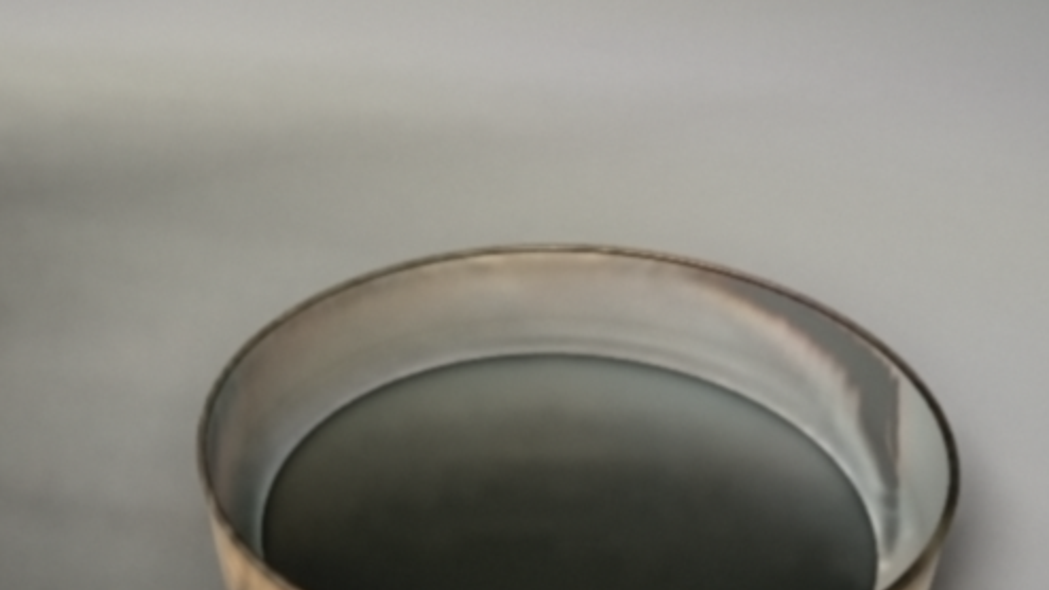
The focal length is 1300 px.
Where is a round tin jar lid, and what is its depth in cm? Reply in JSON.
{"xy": [425, 476], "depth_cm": 14.5}
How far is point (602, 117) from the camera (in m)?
0.238
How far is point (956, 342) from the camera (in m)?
0.166
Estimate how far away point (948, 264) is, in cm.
18.4
